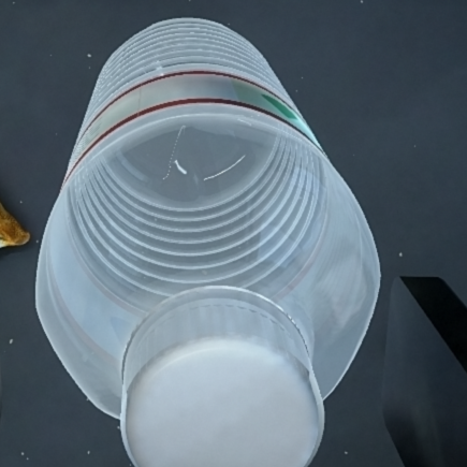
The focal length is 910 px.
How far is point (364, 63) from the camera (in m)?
0.294
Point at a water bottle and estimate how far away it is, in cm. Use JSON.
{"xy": [166, 193], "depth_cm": 14.2}
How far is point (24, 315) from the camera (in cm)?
32.9
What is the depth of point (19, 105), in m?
0.301
